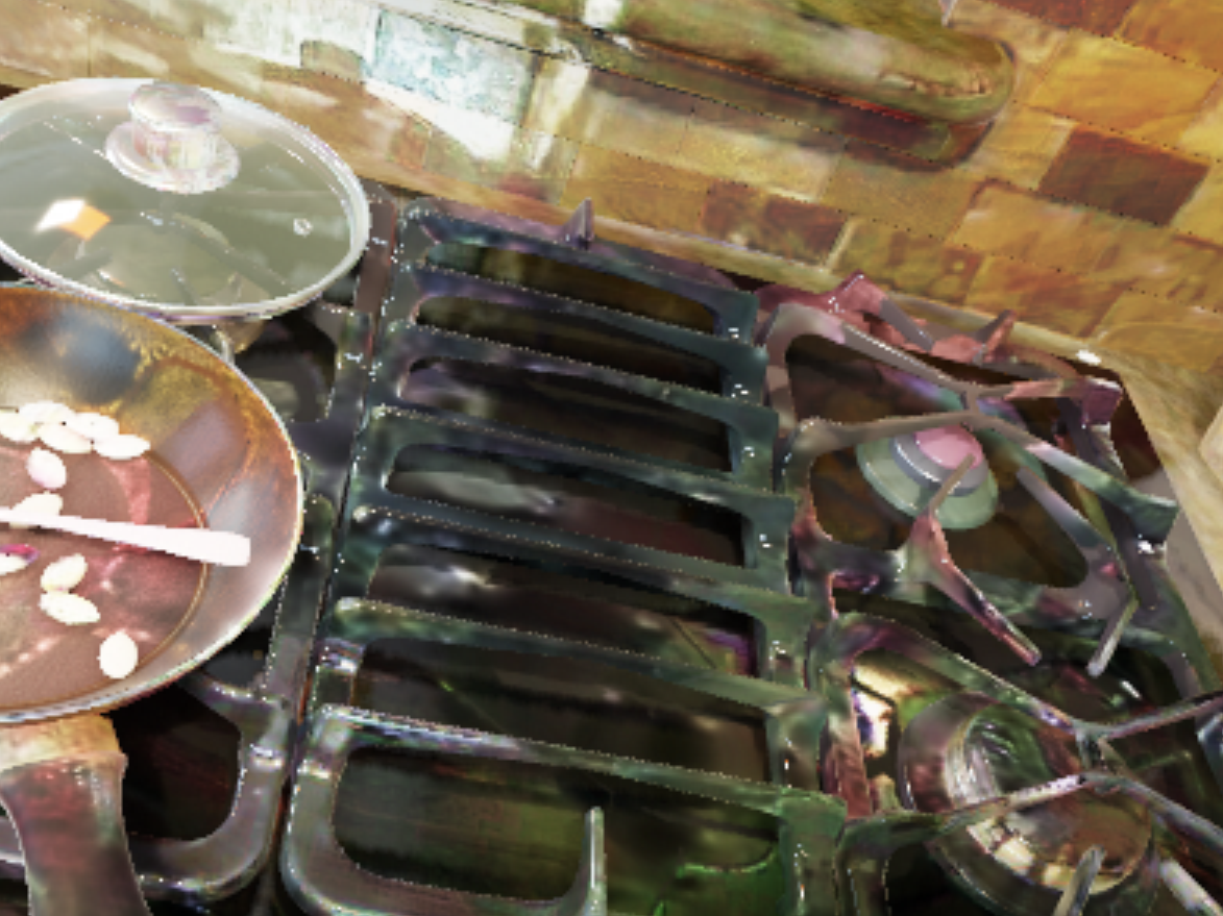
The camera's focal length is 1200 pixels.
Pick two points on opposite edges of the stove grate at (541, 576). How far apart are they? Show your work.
Actual size: about 20.9 cm
Edge pixels: (334, 545), (812, 617)
Apparent size = sqrt((812 - 334)^2 + (617 - 545)^2) = 483 px
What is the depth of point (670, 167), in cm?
77.8
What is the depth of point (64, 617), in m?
0.409
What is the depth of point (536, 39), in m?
0.708
